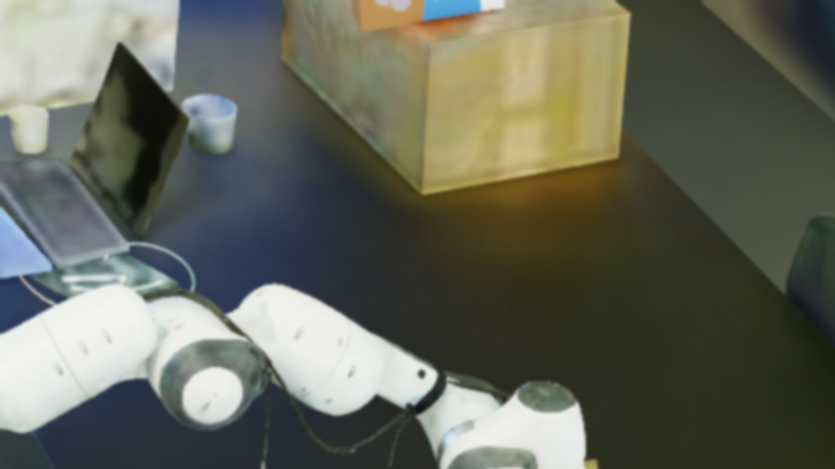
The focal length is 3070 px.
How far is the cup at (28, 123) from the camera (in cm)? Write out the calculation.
Physical size ≈ 8.2 cm
Edges: (28, 105), (28, 153)
Size in the image = 153 - 105 = 48 px
Distance from the camera = focal length · physical size / size in the image = 3070 · 8.2 / 48 = 524.5 cm
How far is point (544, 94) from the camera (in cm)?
500.7
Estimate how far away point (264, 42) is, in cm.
539.2
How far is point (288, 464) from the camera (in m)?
4.296
